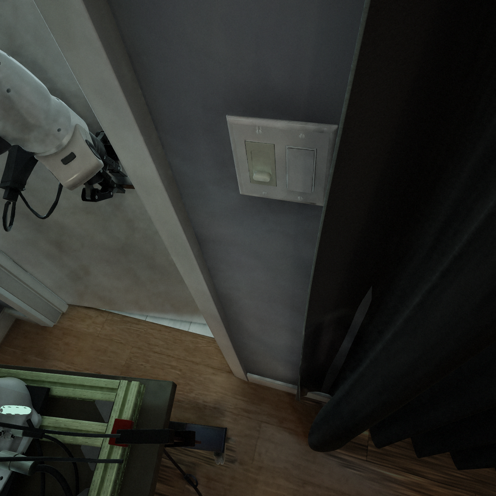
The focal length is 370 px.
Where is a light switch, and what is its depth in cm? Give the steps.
Pixel: (300, 183)
Edges: (287, 169), (313, 171)
Size in pixels = sqrt((313 - 287)^2 + (171 - 169)^2) = 26 px
Real size: about 2.9 cm
Depth = focal length * real size / size in pixels = 370 * 2.9 / 26 = 41.3 cm
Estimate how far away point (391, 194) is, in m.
0.41
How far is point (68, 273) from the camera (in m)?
1.34
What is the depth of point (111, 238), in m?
1.05
